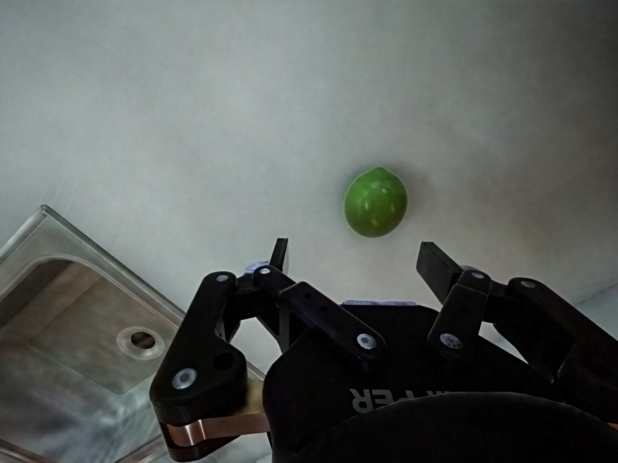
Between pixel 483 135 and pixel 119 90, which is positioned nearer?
pixel 119 90

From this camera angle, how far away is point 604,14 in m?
0.201

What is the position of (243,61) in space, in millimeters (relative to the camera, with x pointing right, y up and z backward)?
(-55, 143, -206)

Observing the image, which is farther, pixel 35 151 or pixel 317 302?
pixel 35 151

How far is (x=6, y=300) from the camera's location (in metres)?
0.305

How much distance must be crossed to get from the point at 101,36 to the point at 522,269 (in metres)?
0.482

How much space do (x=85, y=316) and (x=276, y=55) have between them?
54.2 cm

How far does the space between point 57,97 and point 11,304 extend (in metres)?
0.314

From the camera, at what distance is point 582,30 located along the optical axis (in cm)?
20.5

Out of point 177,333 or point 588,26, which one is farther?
point 588,26

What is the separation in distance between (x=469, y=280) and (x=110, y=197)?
310 millimetres

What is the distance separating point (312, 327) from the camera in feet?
0.269

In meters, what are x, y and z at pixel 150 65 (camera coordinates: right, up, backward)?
(-0.132, 0.139, -0.205)

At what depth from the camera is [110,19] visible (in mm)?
192

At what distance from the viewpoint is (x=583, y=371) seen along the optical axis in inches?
2.74

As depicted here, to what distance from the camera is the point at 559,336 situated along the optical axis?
0.088 m

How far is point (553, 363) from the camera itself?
0.307ft
